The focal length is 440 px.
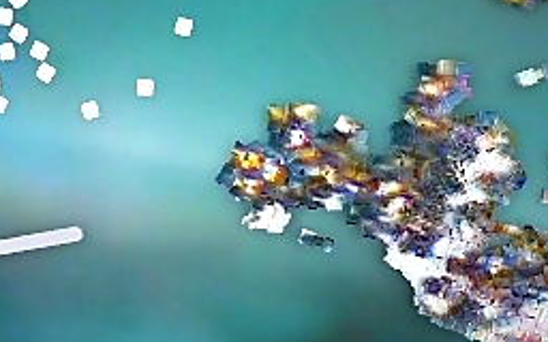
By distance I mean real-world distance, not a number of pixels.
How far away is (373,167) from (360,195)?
0.70 inches

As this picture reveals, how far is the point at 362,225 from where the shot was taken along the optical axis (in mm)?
273

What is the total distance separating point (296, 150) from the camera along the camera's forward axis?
0.27m

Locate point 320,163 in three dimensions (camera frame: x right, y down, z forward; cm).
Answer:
(2.2, -0.1, 27.5)

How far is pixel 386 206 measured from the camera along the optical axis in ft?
0.91

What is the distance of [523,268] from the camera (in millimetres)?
285

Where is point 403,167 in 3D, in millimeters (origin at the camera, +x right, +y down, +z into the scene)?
(70, 2, 276)

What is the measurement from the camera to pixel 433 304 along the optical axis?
0.28m

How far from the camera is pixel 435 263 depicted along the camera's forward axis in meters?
0.28

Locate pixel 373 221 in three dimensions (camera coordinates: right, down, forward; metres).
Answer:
(0.054, 0.033, 0.274)

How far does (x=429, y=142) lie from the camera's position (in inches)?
11.04

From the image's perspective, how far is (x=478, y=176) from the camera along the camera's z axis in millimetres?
287

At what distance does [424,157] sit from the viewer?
0.28 m
